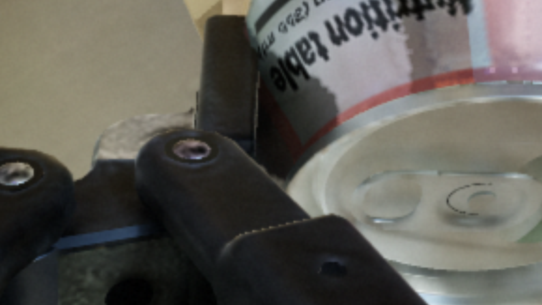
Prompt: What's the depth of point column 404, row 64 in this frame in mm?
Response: Approximately 133 mm.

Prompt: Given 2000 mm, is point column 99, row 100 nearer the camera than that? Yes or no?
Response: Yes

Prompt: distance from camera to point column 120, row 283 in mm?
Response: It's 119 mm away.

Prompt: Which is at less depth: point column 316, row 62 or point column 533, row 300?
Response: Pretty sure it's point column 316, row 62.

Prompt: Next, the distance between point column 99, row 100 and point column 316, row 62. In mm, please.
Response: Roughly 636 mm in a straight line.

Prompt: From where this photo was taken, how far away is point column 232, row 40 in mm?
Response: 151 mm from the camera.

